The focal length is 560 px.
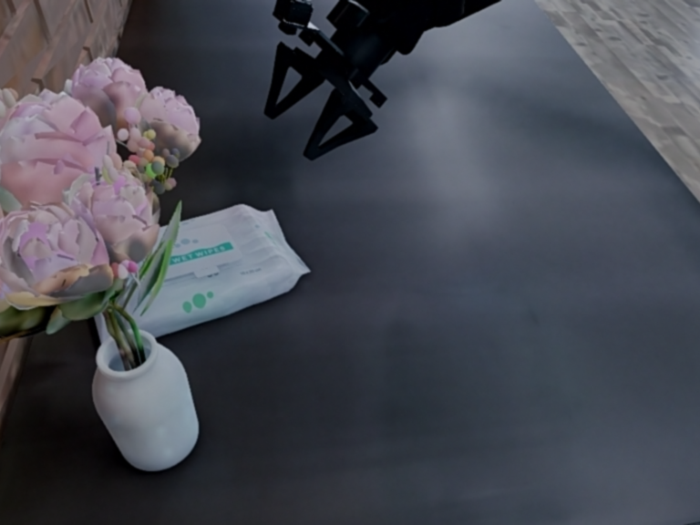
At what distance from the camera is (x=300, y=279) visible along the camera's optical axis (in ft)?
2.03

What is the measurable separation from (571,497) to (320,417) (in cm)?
22.7

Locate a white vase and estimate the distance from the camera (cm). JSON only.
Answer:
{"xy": [159, 405], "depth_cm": 40.4}

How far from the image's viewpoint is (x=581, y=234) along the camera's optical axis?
0.69 metres

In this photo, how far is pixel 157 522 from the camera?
1.449 feet

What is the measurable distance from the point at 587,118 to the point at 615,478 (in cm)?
60.6

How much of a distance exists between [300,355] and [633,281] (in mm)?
400

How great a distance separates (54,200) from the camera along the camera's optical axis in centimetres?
29.1

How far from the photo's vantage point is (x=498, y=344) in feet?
1.88

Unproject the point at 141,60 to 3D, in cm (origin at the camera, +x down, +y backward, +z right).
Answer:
(-31.7, -90.9, -32.6)

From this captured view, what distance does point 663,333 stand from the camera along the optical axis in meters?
0.59

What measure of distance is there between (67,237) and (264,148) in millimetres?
538

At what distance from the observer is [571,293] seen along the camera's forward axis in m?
0.63

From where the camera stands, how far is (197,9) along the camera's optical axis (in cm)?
104.7

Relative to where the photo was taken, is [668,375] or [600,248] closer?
[668,375]

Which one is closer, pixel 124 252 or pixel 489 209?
pixel 124 252

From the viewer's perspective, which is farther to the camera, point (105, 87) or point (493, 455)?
point (493, 455)

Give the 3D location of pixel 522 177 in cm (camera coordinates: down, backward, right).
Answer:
(-11.8, -76.9, 24.0)
